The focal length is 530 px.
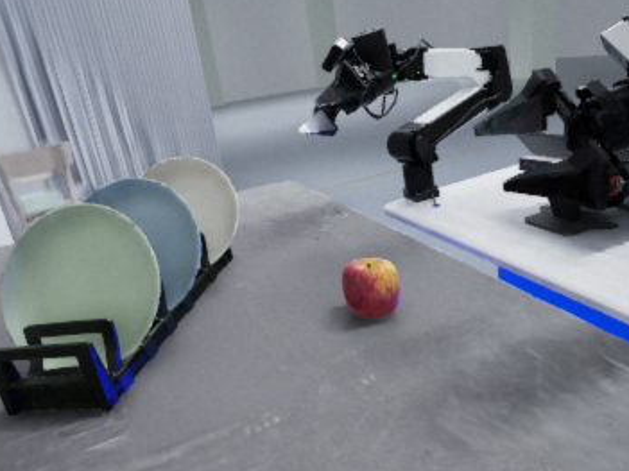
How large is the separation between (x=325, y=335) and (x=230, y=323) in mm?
140

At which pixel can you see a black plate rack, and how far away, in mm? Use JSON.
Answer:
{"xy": [54, 393], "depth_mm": 561}

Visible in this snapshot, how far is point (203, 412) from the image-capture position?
20.54 inches

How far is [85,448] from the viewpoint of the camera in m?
0.502

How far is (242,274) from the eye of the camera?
838mm

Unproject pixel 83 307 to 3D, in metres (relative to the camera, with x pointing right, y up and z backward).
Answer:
(-0.269, -0.084, -0.634)

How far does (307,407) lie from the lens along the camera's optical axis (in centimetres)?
50.2

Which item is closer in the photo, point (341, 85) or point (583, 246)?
point (583, 246)

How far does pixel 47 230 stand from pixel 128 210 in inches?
4.79

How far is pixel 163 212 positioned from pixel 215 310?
15.3cm

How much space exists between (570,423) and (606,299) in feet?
0.770

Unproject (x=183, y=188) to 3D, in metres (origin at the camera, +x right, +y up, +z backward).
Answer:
(-0.217, 0.078, -0.893)

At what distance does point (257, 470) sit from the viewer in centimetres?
43.7

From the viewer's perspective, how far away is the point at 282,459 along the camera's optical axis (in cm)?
44.4

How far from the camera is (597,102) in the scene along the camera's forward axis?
448 millimetres

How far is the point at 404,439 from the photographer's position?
0.440m

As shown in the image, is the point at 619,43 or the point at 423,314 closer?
the point at 619,43

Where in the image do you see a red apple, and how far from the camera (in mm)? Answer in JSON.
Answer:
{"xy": [371, 296], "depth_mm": 615}

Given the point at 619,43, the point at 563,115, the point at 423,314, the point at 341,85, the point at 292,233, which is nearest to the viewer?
the point at 619,43
